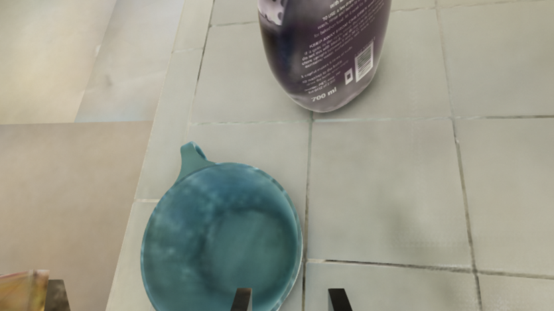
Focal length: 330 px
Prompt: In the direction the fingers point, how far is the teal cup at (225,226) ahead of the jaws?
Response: 10.7 cm

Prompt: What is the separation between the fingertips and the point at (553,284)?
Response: 17.7 cm

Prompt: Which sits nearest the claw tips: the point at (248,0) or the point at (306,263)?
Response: the point at (306,263)

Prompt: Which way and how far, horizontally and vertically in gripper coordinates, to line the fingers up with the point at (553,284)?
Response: 16.6 cm to the right, then 1.6 cm down

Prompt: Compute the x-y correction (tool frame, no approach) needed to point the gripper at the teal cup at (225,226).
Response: 4.8 cm to the left, then 0.5 cm up

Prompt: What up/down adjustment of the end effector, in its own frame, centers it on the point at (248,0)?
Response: 21.8 cm up

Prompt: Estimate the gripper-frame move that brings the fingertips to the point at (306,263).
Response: 1.4 cm to the right, then 1.6 cm down, then 9.0 cm forward

